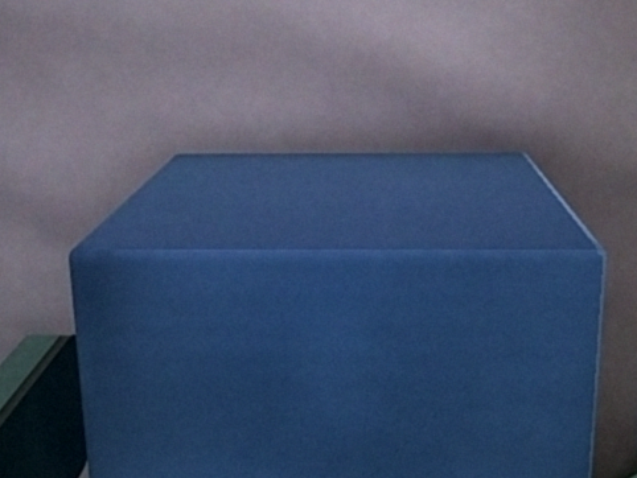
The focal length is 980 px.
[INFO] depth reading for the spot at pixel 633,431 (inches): 8.1
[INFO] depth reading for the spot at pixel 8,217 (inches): 7.7
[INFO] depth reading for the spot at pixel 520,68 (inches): 7.0
